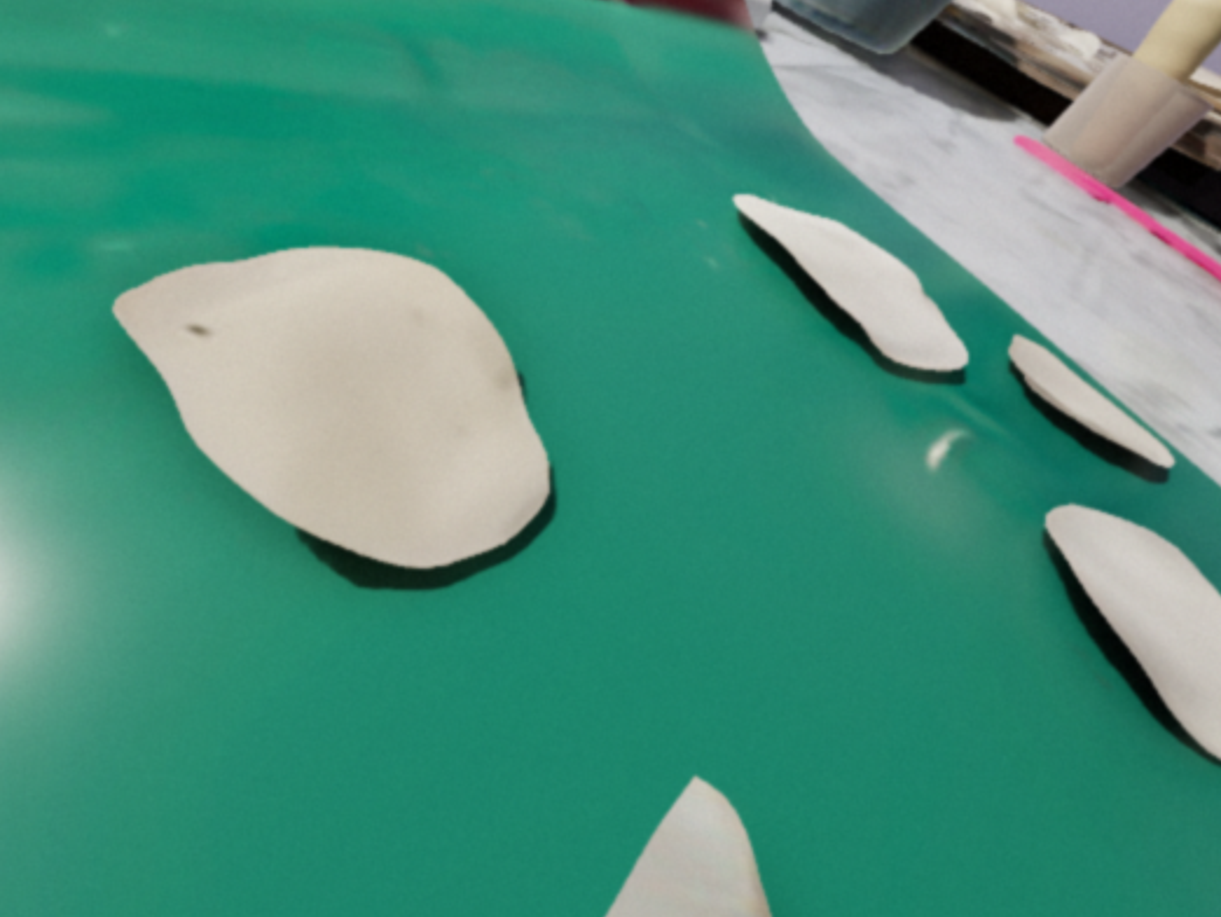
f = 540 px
Input: Can I get the width of the thin off-white disc at column 412, row 445 (inches)?
Output: about 1.5 inches
Input: From the camera, how far is the thin off-white disc at column 412, row 445 (inches)?
Output: about 2.6 inches
